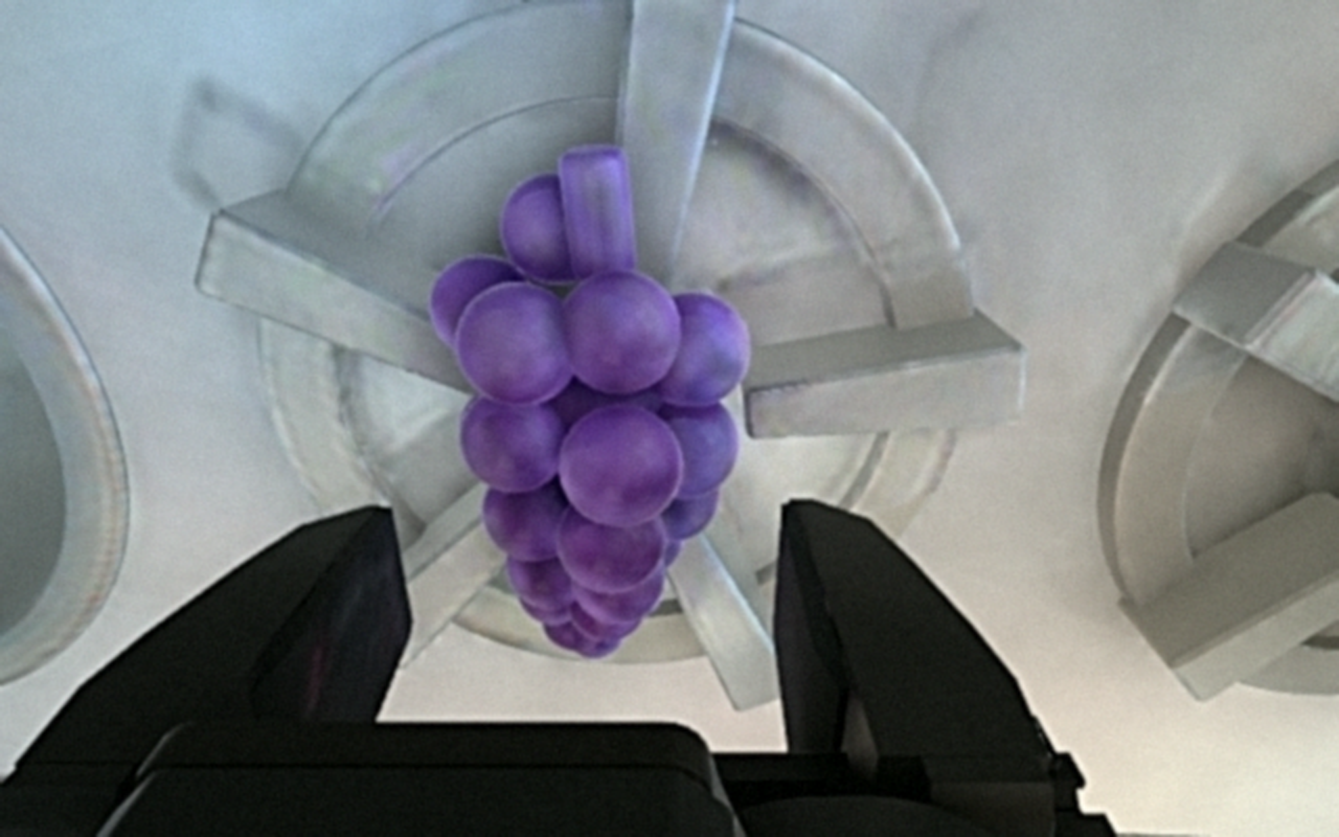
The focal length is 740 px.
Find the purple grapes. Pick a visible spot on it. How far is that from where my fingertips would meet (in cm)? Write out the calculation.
Where the fingertips would meet: at (591, 558), depth ≈ 10.8 cm
Purple grapes: at (601, 519), depth ≈ 9.9 cm
Forward = object depth − fingertip depth = 9.9 − 10.8 = -0.9 cm
Right of the fingertips ≈ 0.2 cm
Down from the fingertips ≈ -0.7 cm
Distance = √(forward² + right² + down²) = √((-0.9)² + 0.2² + (-0.7)²) = 1.2 cm
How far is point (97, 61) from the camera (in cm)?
11.9
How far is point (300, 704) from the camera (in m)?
0.076
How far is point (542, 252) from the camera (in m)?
0.103
